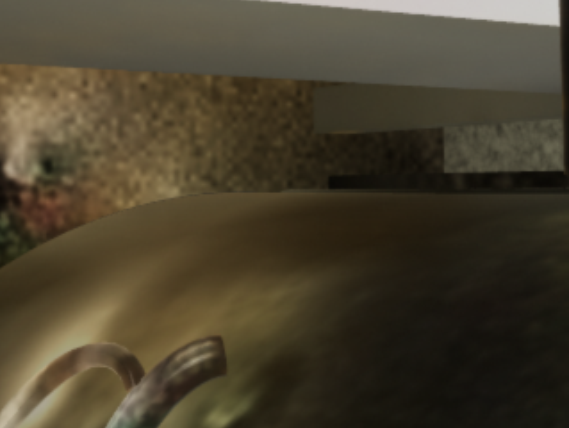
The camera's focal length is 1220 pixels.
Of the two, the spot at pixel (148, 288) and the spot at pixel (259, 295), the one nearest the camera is the spot at pixel (259, 295).
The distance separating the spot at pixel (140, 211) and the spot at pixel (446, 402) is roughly 388 mm.
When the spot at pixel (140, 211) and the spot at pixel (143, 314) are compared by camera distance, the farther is the spot at pixel (140, 211).
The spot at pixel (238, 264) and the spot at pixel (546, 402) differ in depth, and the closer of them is the spot at pixel (546, 402).
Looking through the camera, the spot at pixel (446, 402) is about 310 mm away.
